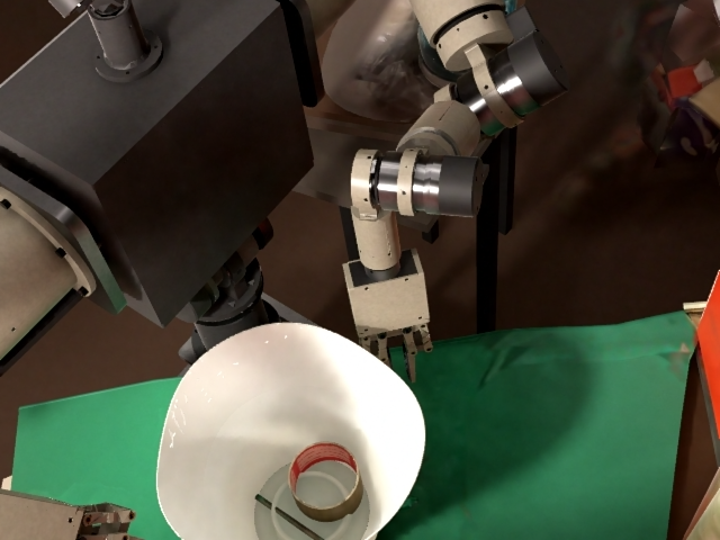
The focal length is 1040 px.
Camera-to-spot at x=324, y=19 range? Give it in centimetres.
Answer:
It's 122.1cm away.
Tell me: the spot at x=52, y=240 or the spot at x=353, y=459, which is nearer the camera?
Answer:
That's the spot at x=52, y=240.
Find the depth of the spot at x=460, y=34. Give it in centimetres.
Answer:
The camera is 117.2cm from the spot at x=460, y=34.
